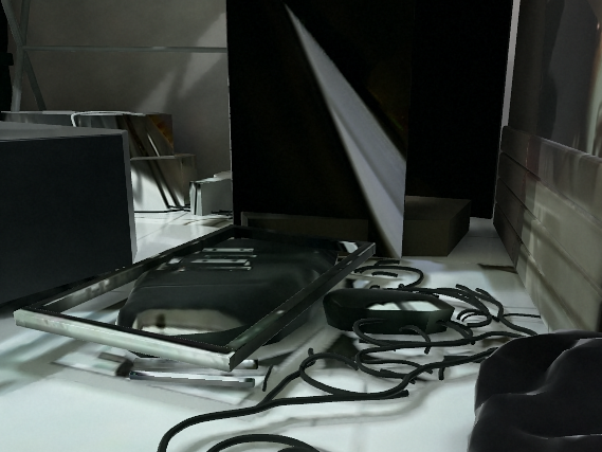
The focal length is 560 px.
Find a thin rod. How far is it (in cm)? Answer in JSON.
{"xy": [141, 376], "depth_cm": 59.9}
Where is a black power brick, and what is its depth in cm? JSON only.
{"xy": [363, 301], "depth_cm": 72.7}
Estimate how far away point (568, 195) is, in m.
0.67
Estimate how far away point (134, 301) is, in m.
0.68
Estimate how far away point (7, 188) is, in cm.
71.5
